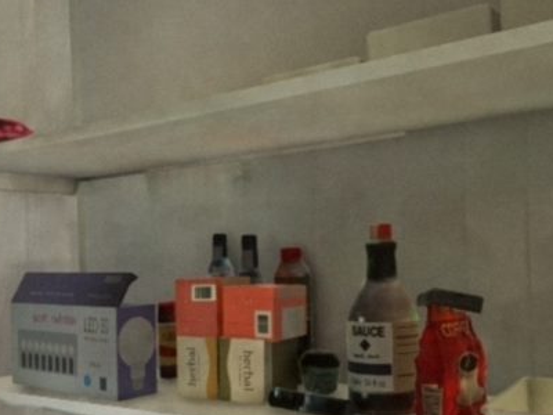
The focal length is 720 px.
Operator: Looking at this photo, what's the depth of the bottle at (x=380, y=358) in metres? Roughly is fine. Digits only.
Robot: 0.84
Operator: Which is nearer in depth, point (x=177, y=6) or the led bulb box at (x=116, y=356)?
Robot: led bulb box at (x=116, y=356)
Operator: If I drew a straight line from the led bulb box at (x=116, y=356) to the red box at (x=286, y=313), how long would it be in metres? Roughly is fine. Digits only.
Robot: 0.25
